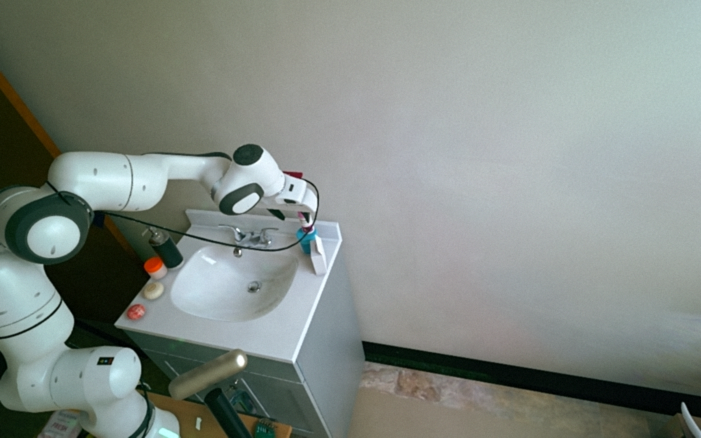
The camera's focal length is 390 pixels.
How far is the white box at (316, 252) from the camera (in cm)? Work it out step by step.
True span ≈ 11.2 cm
Edge pixels: (313, 240), (323, 274)
Apparent span = sqrt((323 - 313)^2 + (274 - 240)^2) = 35 px
Distance = focal length * true span / apparent span = 390 * 11.2 / 35 = 124.8 cm
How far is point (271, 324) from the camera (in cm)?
114.2
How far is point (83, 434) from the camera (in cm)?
102.1
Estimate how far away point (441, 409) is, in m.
1.739
